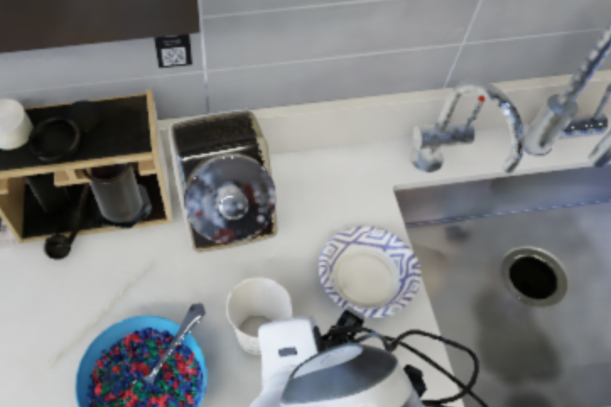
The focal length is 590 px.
the black lid near (64, 139) depth estimate: 82.3cm
estimated width of the black lid near (64, 139): 7.2cm
distance the patterned paper bowl near (363, 269) to the black lid near (64, 139): 49.3cm
camera-to-dark cylindrical container near (117, 195) distance: 86.7cm
